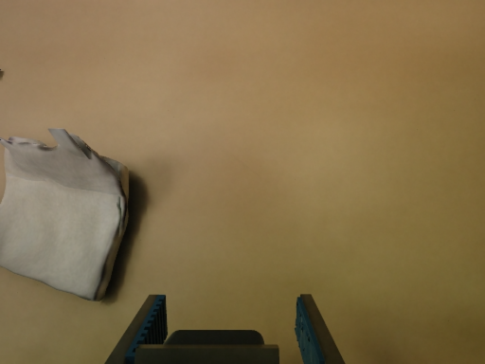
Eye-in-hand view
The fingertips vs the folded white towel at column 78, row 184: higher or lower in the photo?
lower
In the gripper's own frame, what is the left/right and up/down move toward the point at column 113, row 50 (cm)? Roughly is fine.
left 15 centimetres, then up 20 centimetres
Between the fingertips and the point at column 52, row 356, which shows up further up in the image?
the fingertips
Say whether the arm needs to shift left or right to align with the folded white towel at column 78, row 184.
left
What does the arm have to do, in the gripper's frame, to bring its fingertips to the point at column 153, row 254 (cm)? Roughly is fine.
left 8 centimetres, then down 2 centimetres, then forward 12 centimetres
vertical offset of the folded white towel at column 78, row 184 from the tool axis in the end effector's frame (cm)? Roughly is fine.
up 5 centimetres
